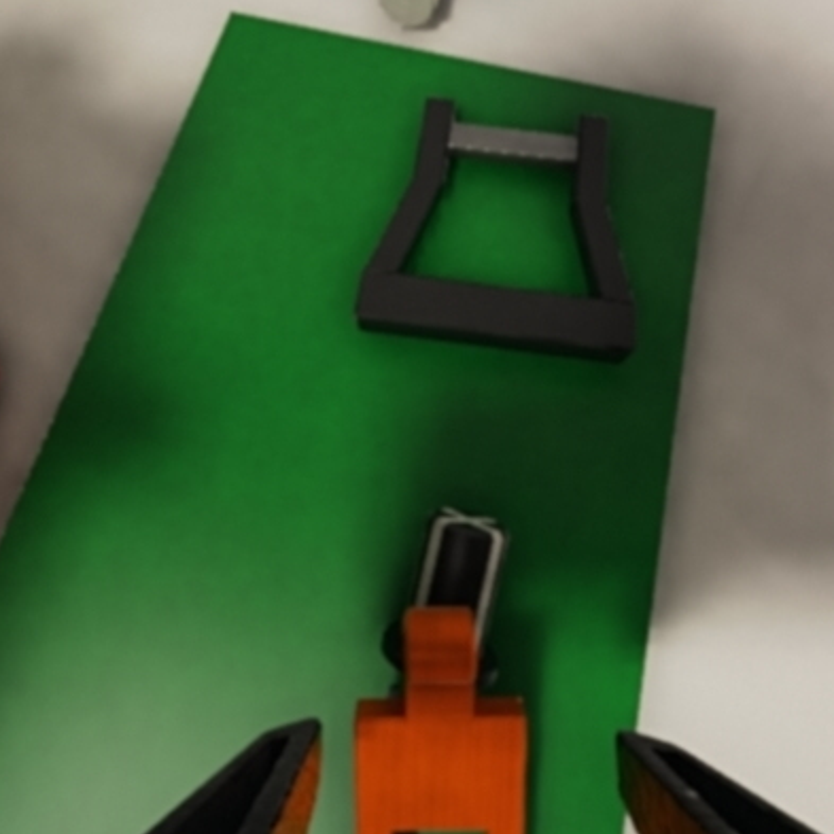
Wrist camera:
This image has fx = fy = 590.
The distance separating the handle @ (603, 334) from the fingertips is 0.091 m.
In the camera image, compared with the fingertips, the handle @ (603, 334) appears higher.
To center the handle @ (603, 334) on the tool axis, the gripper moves 0.036 m right and 0.077 m up.
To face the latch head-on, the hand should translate 0.004 m left and 0.007 m down.
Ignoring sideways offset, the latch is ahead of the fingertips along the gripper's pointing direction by 0.007 m.
